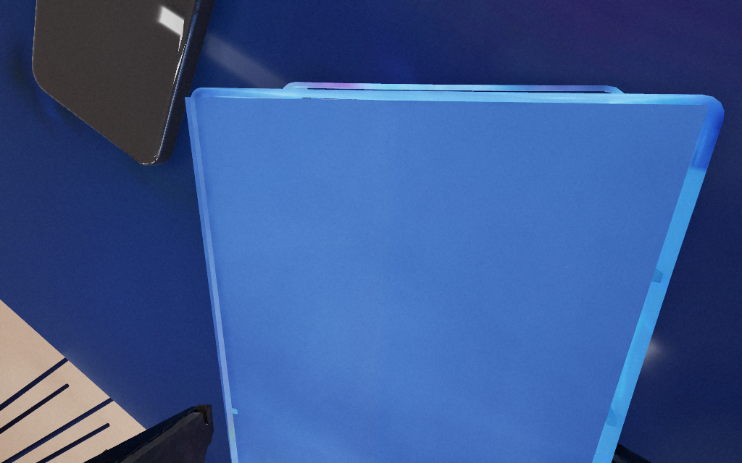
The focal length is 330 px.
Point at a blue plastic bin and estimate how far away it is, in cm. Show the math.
Position in the image: (387, 241)
Edge pixels: (207, 272), (672, 272)
Size in the image = 672 - 207 = 465 px
Actual size: about 8.8 cm
Depth = focal length * actual size / size in the image = 330 * 8.8 / 465 = 6.2 cm
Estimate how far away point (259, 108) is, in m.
0.062
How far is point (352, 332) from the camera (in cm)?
7.0
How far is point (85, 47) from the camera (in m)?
0.123
